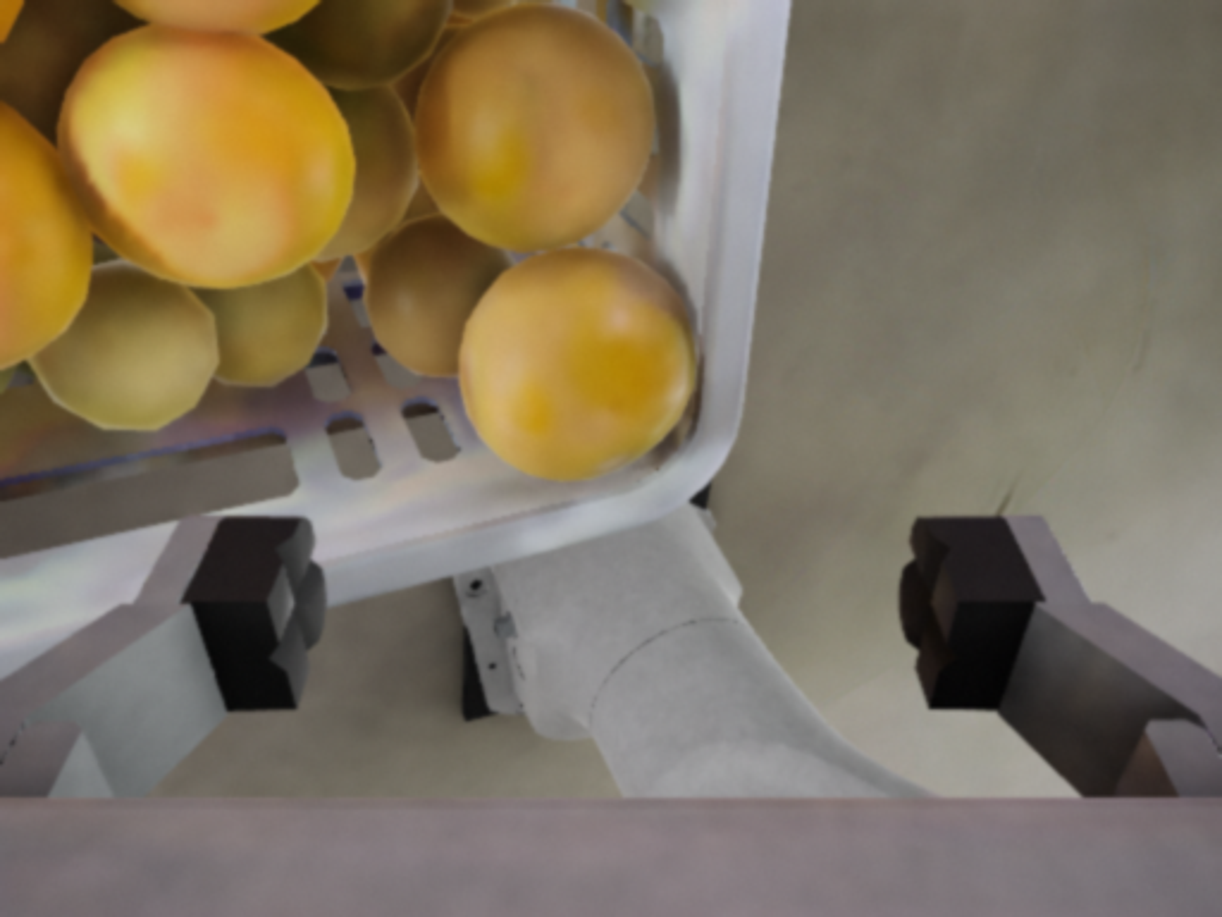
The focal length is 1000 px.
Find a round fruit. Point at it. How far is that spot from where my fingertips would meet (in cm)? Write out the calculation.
Where the fingertips would meet: at (612, 549), depth ≈ 12.9 cm
Round fruit: at (616, 380), depth ≈ 25.5 cm
Ahead = object depth - fingertip depth = 25.5 - 12.9 = 12.6 cm
Right of the fingertips ≈ 0.1 cm
Down from the fingertips ≈ -3.1 cm
Straight-line distance = √(ahead² + right² + down²) = √(12.6² + 0.1² + (-3.1)²) = 13.0 cm
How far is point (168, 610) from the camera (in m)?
0.107
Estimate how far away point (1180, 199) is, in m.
0.735
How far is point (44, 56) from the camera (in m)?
0.212
